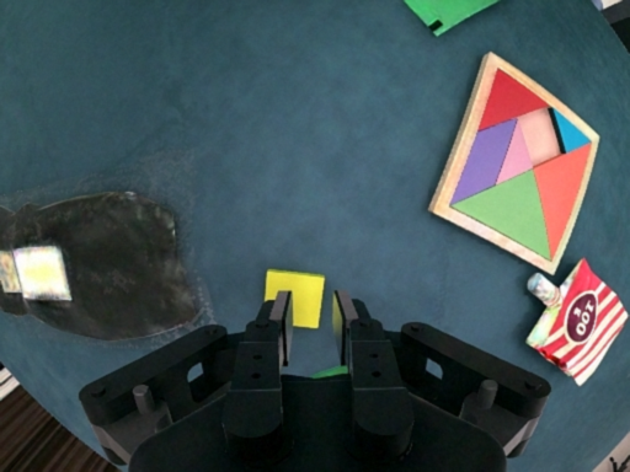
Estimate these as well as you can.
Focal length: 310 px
I'd like the distance from the camera to the wooden tangram board seen at 537,144. In inches, please. Answer: 6.9
Please report the distance between the lens and the red striped pouch seen at 592,316. In inches, please. Answer: 7.0
From the camera, how far is point 123,427? In inches, please. Answer: 2.4
depth of point 366,105
In inches, please. Answer: 6.9
